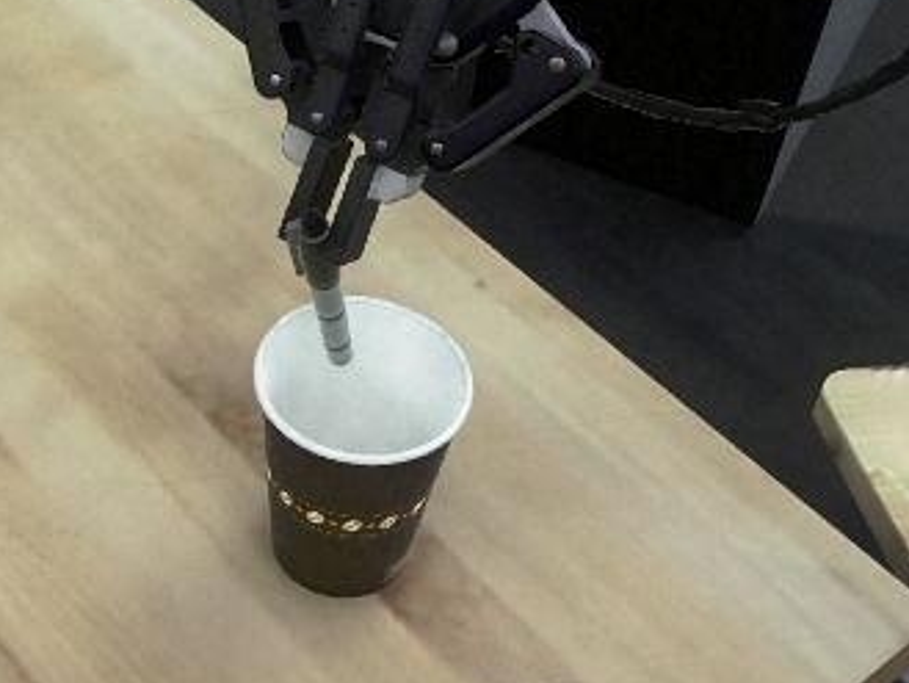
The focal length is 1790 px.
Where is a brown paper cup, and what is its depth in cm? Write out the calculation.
Location: (349, 418)
Endpoints: (363, 295), (363, 597)
Apparent size = 597 - 295 = 302 px
True size ≈ 12.9 cm
Distance from the camera = focal length * true size / apparent size = 1790 * 12.9 / 302 = 76.5 cm
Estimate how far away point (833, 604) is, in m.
0.776
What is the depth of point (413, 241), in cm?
93.3
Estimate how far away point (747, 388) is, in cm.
205.8
